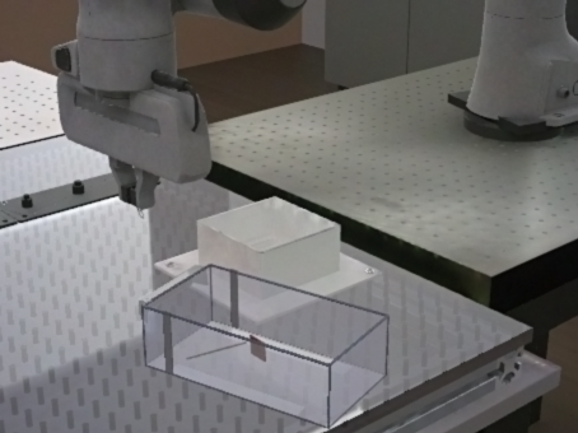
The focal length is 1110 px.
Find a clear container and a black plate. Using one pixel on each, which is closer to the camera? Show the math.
Clear container: pixel (312, 340), depth ~ 102.0 cm
Black plate: pixel (65, 195), depth ~ 136.9 cm
Compare the depths: 102.0 < 136.9
Answer: clear container
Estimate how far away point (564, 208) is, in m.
1.324
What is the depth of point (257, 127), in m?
1.589
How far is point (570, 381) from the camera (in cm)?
246.3
